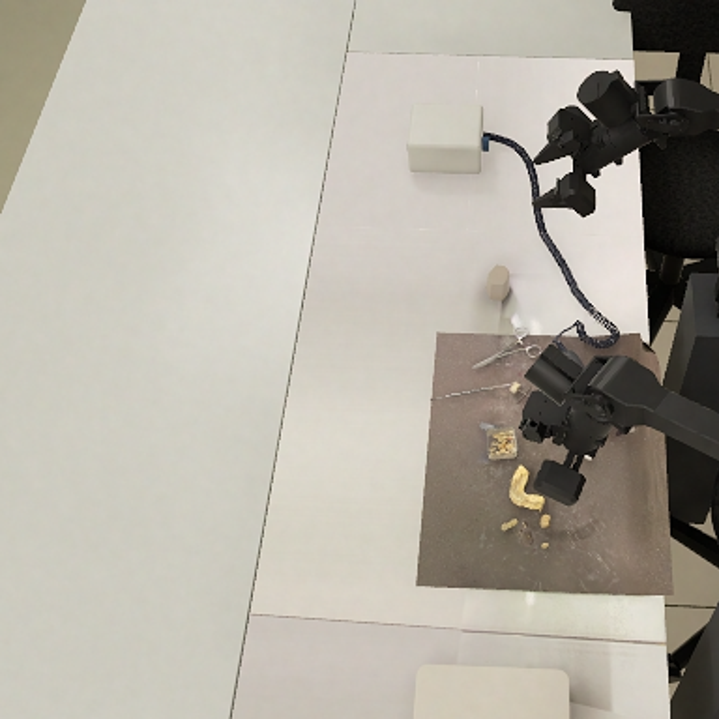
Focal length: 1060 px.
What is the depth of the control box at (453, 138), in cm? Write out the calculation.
Real span ≈ 15.4 cm
Edge pixels: (408, 138), (488, 138)
Span in pixels = 488 - 408 = 80 px
Depth = focal length × real span / span in pixels = 1060 × 15.4 / 80 = 204.1 cm
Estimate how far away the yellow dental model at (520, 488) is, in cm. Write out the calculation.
Real span ≈ 5.9 cm
Edge pixels: (513, 475), (532, 509)
Span in pixels = √((532 - 513)² + (509 - 475)²) = 39 px
Depth = focal length × real span / span in pixels = 1060 × 5.9 / 39 = 160.4 cm
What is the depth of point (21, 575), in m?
1.590
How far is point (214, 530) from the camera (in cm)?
163.0
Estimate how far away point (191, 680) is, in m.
1.500
